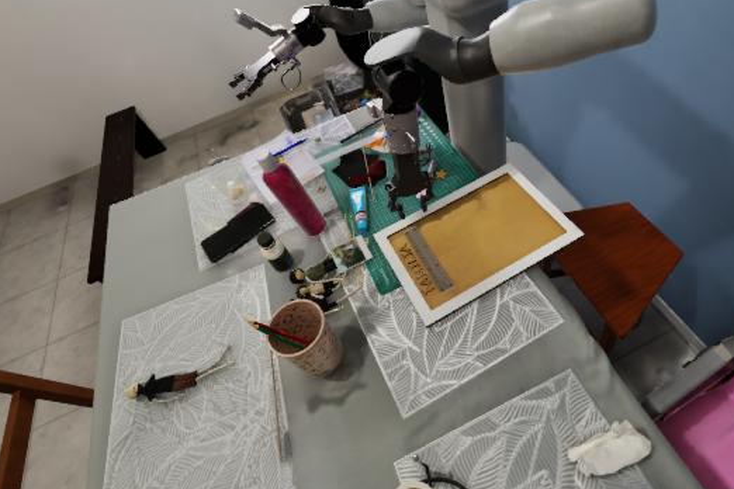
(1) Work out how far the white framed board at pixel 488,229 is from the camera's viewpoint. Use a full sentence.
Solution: The white framed board at pixel 488,229 sits 0.844 metres from the camera.
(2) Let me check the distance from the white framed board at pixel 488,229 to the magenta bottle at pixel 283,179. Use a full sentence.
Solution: The real-world distance between the white framed board at pixel 488,229 and the magenta bottle at pixel 283,179 is approximately 0.401 metres.
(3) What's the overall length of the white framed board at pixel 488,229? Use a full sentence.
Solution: At its longest, the white framed board at pixel 488,229 measures roughly 0.336 metres.
